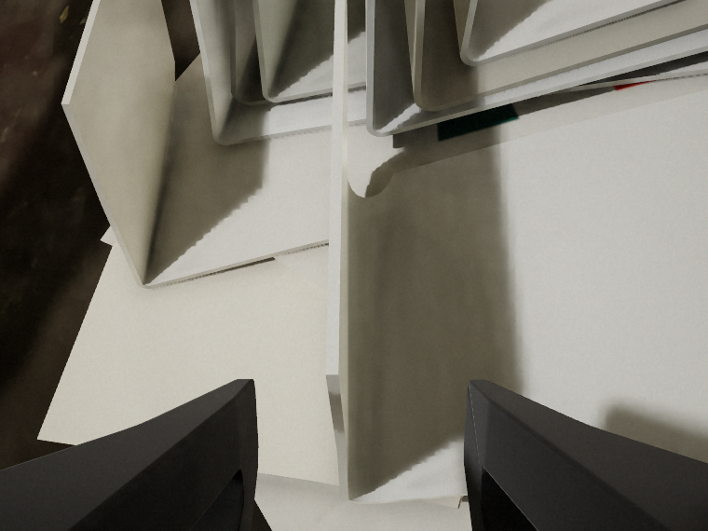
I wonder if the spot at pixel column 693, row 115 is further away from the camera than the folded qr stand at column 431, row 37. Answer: No
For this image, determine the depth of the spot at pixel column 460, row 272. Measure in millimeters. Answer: About 207 millimeters
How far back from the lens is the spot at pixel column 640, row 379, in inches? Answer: About 6.8 inches
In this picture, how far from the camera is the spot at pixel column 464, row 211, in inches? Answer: About 8.5 inches
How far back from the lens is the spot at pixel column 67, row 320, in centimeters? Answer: About 32.8 centimeters
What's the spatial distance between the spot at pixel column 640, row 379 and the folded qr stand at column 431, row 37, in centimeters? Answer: About 12.6 centimeters
